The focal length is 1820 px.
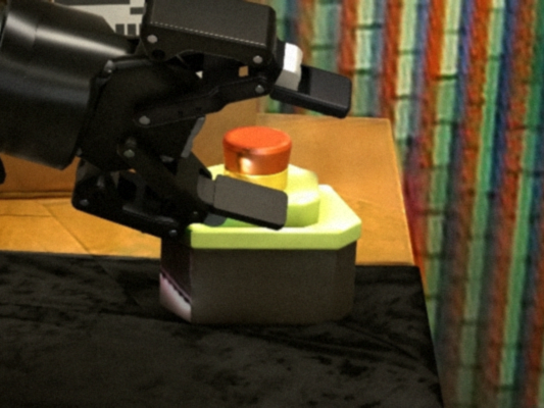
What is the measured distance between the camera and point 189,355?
103.9 cm

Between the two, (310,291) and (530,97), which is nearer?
(310,291)

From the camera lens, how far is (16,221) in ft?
3.967

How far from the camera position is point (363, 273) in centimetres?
115.4

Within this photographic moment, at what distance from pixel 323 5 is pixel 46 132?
85.7 centimetres

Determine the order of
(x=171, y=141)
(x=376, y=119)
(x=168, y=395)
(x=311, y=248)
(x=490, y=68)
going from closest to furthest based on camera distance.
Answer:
1. (x=171, y=141)
2. (x=168, y=395)
3. (x=311, y=248)
4. (x=376, y=119)
5. (x=490, y=68)

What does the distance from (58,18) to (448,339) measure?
3.332 ft

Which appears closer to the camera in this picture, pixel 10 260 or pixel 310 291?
pixel 310 291

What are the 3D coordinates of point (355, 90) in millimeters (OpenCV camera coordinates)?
(77, -105, 1683)

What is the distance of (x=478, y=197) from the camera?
172.5 cm

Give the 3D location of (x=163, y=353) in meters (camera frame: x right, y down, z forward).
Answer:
(-0.062, 0.085, 1.040)

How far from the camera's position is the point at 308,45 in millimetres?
1666

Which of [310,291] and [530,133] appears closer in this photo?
[310,291]

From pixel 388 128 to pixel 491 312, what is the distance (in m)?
0.413

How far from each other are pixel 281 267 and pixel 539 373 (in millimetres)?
789

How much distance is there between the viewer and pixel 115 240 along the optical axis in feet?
3.900

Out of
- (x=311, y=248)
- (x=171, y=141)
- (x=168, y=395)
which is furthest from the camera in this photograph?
(x=311, y=248)

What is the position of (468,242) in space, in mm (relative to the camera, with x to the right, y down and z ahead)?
(189, 37, 1742)

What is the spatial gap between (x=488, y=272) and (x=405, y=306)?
0.655 metres

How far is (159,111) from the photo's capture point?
0.833 meters

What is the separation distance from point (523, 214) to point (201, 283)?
72.6cm

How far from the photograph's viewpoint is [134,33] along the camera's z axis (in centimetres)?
122.1

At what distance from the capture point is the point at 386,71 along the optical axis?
1.676 metres
